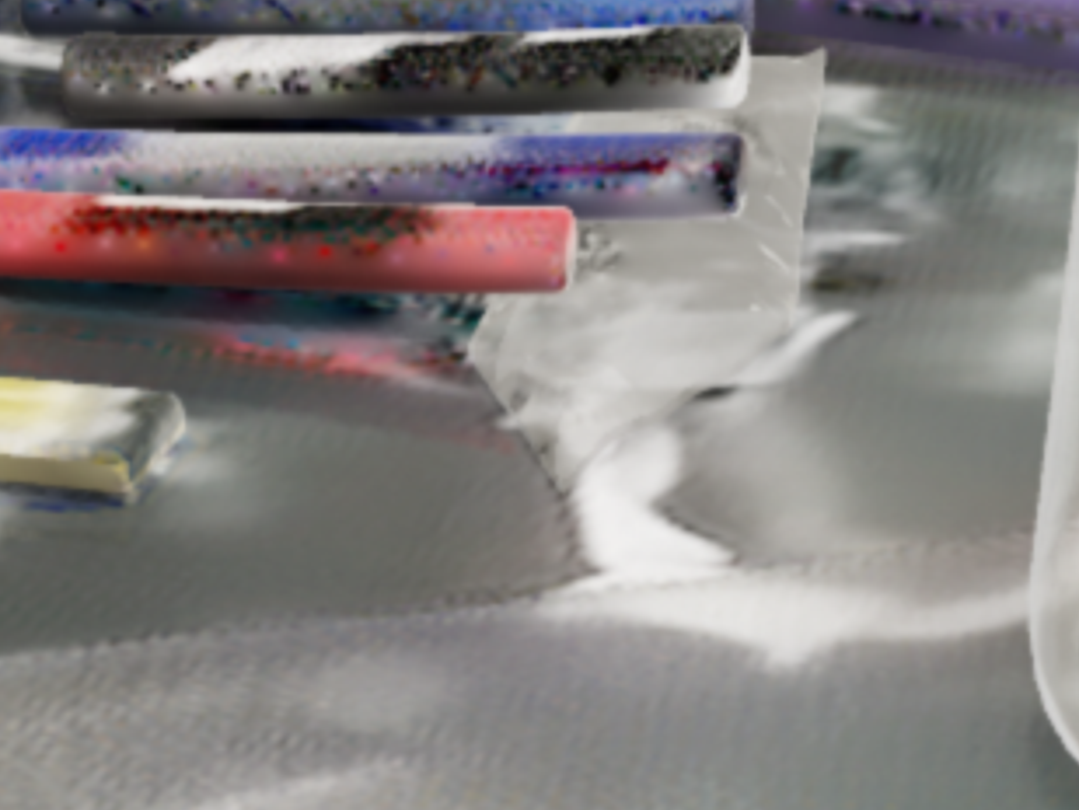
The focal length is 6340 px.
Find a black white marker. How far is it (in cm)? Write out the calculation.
Location: (151, 78)
Opposite edges: (60, 80), (747, 67)
Size in the image = √((747 - 60)² + (80 - 67)²) = 687 px
Real size ≈ 13.8 cm
Distance = focal length × real size / size in the image = 6340 × 13.8 / 687 = 127.4 cm
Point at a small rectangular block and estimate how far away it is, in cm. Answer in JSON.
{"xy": [61, 420], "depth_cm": 117.7}
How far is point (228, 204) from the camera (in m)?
1.217
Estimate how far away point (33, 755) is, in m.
1.109
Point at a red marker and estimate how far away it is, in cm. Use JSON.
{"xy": [214, 256], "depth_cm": 121.3}
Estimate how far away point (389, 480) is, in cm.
117.3
